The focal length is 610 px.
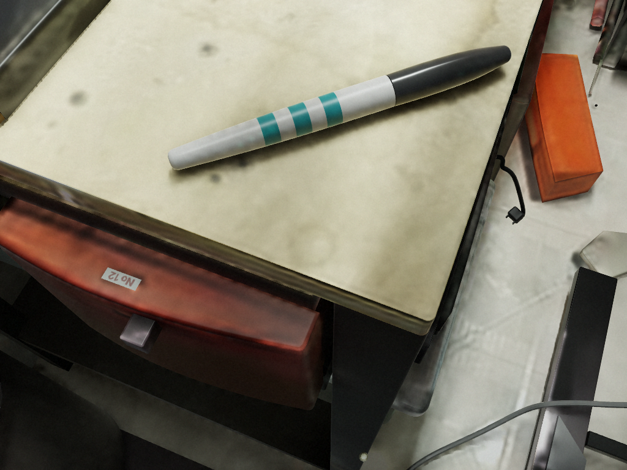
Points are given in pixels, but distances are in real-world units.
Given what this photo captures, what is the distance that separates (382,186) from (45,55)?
0.477 feet

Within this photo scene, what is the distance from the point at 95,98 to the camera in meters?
0.24

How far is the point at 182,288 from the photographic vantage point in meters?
0.24

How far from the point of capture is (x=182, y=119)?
0.781ft

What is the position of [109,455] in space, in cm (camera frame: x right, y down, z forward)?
(-33.5, 36.2, 100.3)

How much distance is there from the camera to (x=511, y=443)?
41.75 inches

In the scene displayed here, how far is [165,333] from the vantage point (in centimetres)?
26.4

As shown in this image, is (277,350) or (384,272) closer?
(384,272)

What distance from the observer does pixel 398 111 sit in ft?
0.78

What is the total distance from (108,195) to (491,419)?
3.284 ft

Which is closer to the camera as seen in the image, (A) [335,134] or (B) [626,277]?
(A) [335,134]

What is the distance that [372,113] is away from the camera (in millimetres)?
233

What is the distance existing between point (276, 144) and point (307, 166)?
0.02 meters

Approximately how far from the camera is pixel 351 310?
0.22 metres

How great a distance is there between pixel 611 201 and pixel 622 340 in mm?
296

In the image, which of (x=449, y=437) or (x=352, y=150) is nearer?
(x=352, y=150)

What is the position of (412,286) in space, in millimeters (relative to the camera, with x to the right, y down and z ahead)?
(33, 17, 205)
